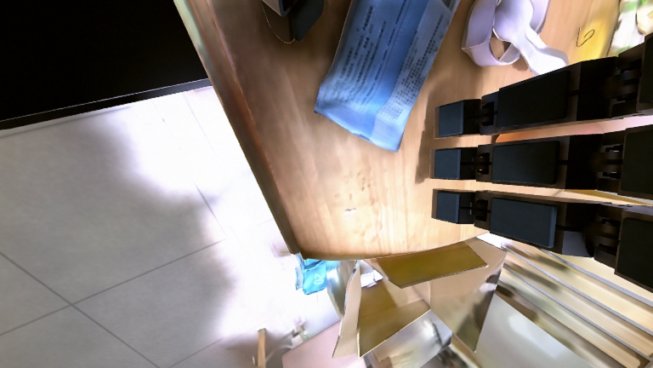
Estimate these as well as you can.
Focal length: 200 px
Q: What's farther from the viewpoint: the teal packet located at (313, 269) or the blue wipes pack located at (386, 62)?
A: the teal packet
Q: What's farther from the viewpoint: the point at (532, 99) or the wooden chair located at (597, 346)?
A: the wooden chair located at (597, 346)
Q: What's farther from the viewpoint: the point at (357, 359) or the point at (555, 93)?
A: the point at (357, 359)
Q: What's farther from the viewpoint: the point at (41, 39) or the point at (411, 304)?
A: the point at (411, 304)
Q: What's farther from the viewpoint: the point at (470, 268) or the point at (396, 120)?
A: the point at (470, 268)
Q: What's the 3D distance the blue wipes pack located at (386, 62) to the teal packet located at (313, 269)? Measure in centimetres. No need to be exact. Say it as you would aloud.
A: fifty-seven centimetres
